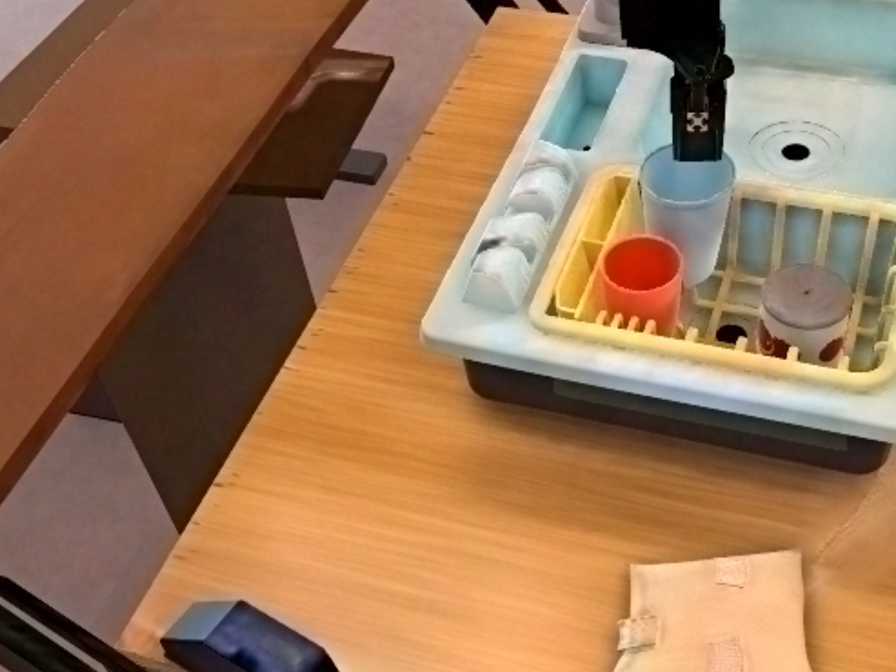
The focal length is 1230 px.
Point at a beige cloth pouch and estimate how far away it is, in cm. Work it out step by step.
Pixel: (735, 611)
Edges: (619, 641), (803, 625)
Apparent size = sqrt((803 - 619)**2 + (641 - 625)**2) = 185 px
Physical size ~ 8.8 cm
Depth = focal length * physical size / apparent size = 1230 * 8.8 / 185 = 58.5 cm
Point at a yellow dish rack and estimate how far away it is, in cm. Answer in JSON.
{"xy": [577, 289], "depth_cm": 66.2}
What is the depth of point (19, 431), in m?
0.61
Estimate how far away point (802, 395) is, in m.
0.59
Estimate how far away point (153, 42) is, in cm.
83.9
